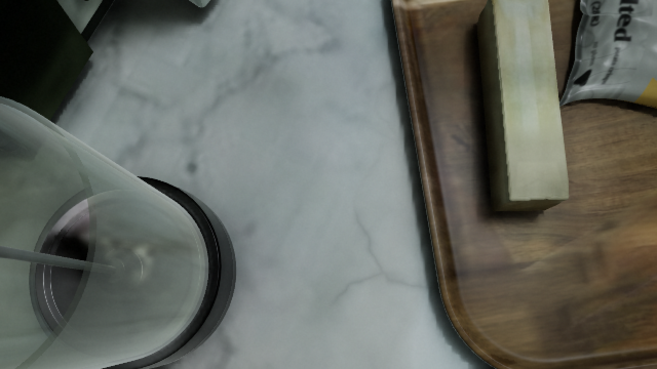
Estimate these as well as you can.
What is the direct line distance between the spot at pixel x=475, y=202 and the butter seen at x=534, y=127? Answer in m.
0.055
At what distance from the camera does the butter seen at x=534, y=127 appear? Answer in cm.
29.5
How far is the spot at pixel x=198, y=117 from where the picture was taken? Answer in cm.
35.1
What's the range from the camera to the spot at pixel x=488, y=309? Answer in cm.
31.2
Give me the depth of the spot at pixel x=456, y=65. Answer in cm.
34.3
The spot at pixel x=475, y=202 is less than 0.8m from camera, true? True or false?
true
